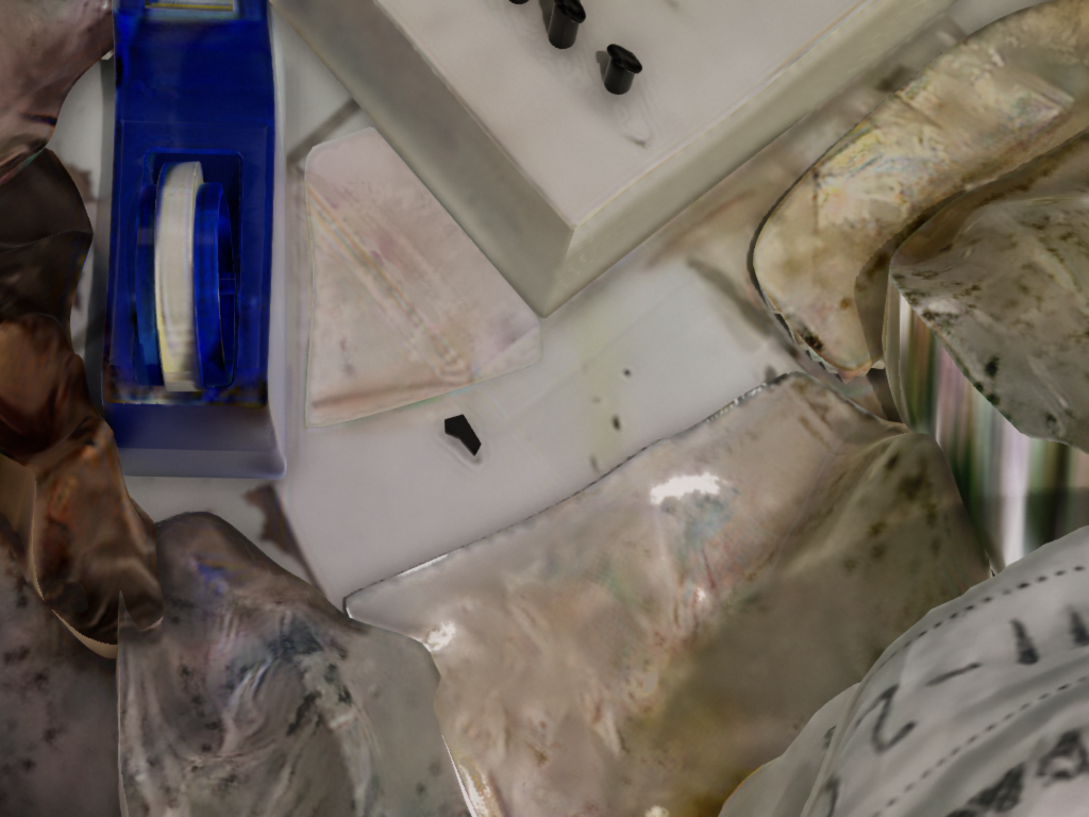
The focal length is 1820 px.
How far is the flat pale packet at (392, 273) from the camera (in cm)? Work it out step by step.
Physical size: about 11.2 cm
Opposite edges: (350, 133), (430, 397)
Apparent size = sqrt((430 - 350)^2 + (397 - 133)^2) = 276 px
Depth = focal length * physical size / apparent size = 1820 * 11.2 / 276 = 73.9 cm
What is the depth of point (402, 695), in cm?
63.8
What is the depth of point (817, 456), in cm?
70.0
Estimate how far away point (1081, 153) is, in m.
0.709
